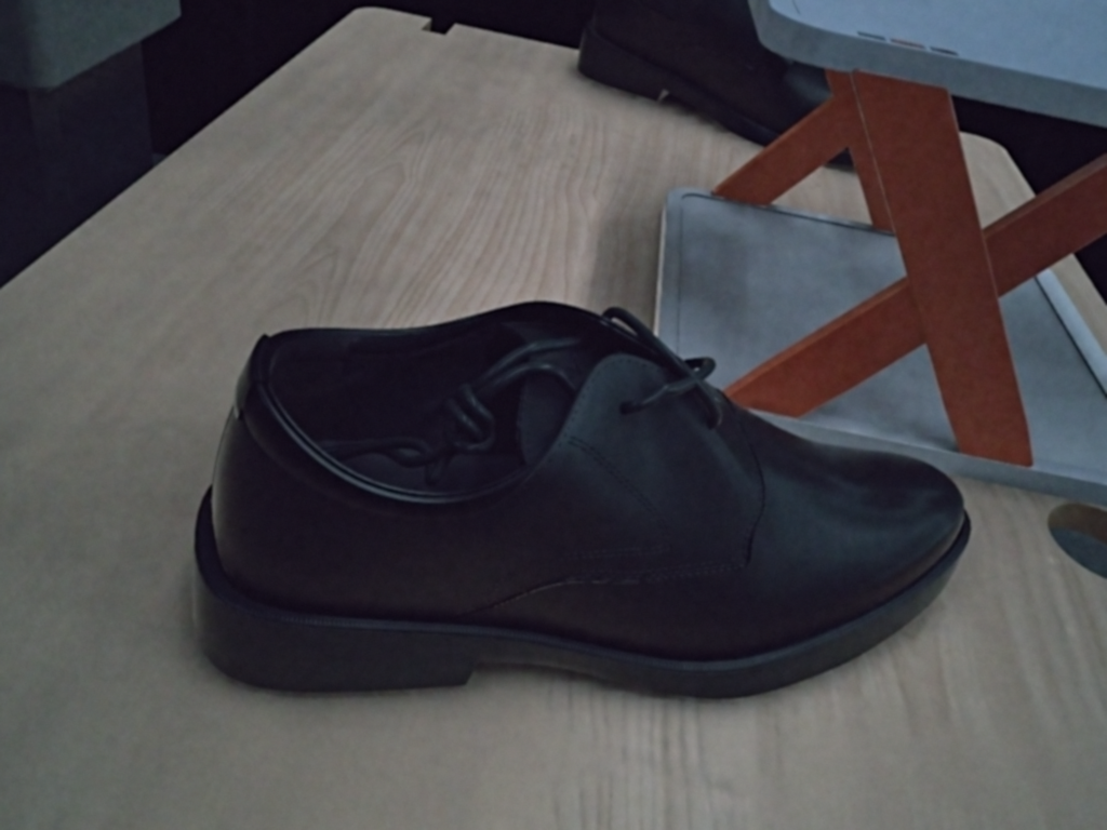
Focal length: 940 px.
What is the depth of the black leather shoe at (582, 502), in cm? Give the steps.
True span ≈ 11.5 cm
Endpoints: (580, 672), (586, 309)
Apparent span = √((586 - 580)² + (672 - 309)²) = 363 px
Distance from the camera = focal length · true span / apparent span = 940 · 11.5 / 363 = 29.8 cm
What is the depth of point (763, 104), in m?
0.731
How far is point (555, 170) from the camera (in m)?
0.642
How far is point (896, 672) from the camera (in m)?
0.340
